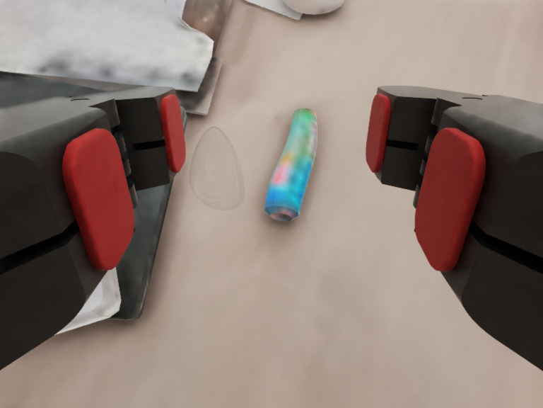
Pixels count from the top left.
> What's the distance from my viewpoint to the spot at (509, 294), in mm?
59 millimeters
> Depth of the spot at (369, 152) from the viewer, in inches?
5.9 inches
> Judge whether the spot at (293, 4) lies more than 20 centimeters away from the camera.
yes
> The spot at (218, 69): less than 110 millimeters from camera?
no
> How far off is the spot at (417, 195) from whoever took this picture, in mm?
116 millimeters
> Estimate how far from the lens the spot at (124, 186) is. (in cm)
8.9 centimeters
